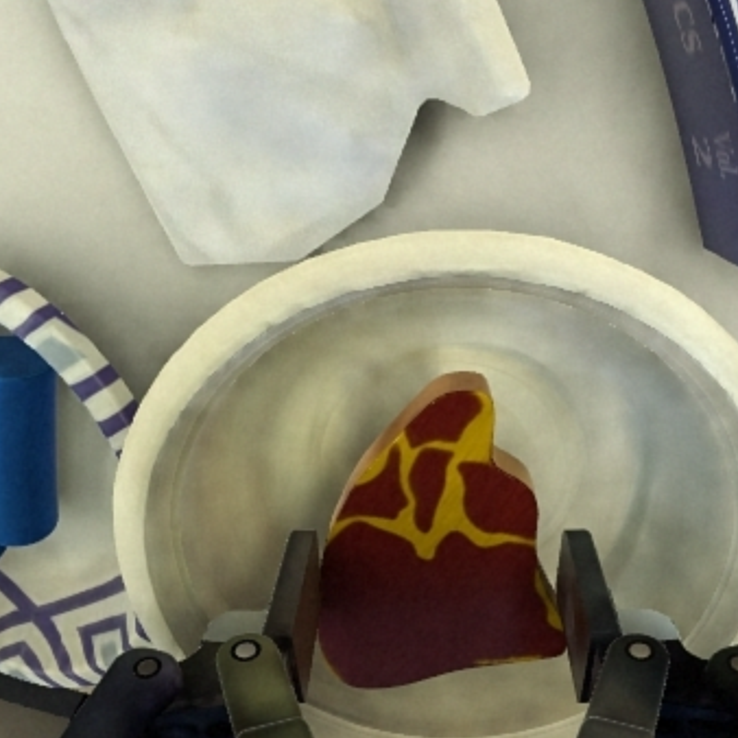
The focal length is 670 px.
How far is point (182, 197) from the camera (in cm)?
15.8
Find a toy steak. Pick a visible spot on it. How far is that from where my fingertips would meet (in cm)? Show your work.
Where the fingertips would meet: at (440, 553), depth ~ 16.2 cm
Toy steak: at (479, 588), depth ~ 15.4 cm
Ahead = object depth - fingertip depth = 15.4 - 16.2 = -0.8 cm
Right of the fingertips ~ 0.9 cm
Down from the fingertips ~ 0.7 cm
Total distance = sqrt(ahead**2 + right**2 + down**2) = sqrt((-0.8)**2 + 0.9**2 + 0.7**2) = 1.4 cm
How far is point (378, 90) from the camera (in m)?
0.138
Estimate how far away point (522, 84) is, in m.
0.113
